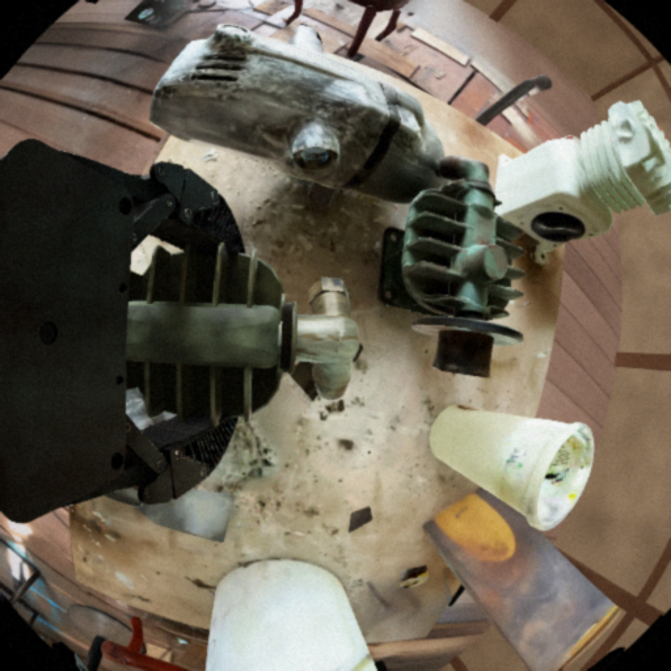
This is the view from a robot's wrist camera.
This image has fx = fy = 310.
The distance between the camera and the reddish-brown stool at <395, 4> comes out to 90.4 cm.
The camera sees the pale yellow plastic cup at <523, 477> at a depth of 19.4 cm.
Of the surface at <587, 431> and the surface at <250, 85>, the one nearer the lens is the surface at <250, 85>.
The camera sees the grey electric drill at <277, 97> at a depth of 17.0 cm.
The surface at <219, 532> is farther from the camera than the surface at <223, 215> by 14.2 cm.
